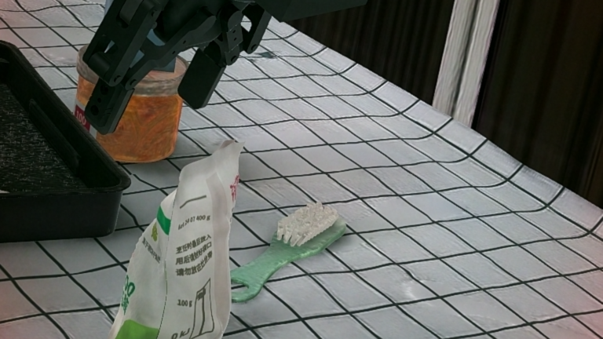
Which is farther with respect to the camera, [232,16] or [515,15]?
[515,15]

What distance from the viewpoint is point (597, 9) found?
142.5 centimetres

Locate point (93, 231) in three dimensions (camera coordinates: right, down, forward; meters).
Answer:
(-0.137, 0.041, 0.937)

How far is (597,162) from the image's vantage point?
145.6 cm

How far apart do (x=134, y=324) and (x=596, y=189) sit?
84.6cm

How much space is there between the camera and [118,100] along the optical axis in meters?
0.866

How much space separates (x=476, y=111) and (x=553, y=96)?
107 mm

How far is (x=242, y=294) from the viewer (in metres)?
0.899

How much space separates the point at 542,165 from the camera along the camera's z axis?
1509 mm

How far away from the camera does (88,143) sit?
993 millimetres

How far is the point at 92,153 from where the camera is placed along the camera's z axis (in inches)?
38.86

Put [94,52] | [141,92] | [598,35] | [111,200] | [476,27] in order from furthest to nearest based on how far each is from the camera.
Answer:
[476,27], [598,35], [141,92], [111,200], [94,52]

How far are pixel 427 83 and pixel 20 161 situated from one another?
2.263 ft

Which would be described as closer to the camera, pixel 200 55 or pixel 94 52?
pixel 94 52

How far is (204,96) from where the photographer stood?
946 mm

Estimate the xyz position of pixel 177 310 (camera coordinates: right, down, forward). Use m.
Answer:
(-0.061, 0.069, 0.701)

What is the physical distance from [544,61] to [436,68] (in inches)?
5.81

